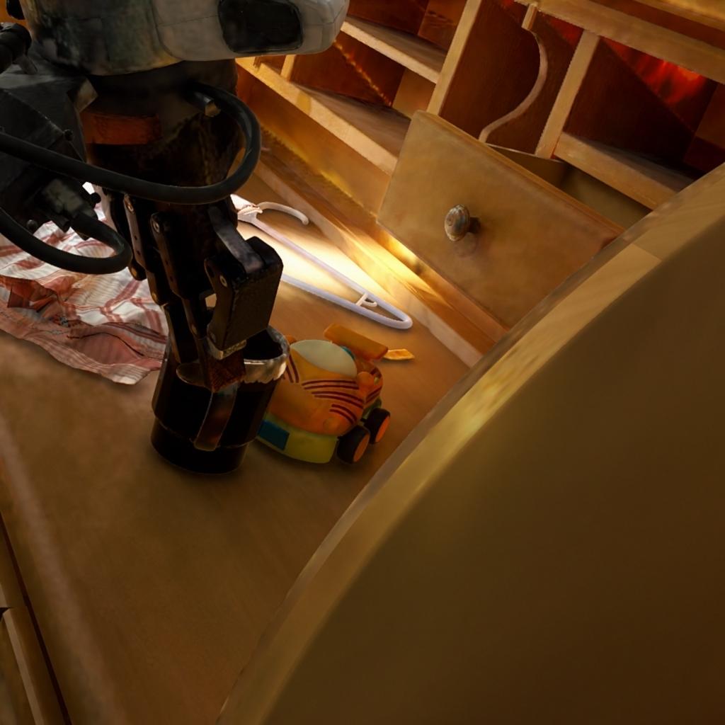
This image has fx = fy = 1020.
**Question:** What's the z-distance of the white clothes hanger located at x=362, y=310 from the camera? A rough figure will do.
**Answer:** 39 inches

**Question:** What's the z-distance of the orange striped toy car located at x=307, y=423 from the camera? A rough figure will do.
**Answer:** 27 inches

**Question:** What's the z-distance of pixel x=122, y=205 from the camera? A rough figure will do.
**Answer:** 20 inches

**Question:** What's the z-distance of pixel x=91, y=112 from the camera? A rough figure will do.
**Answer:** 16 inches

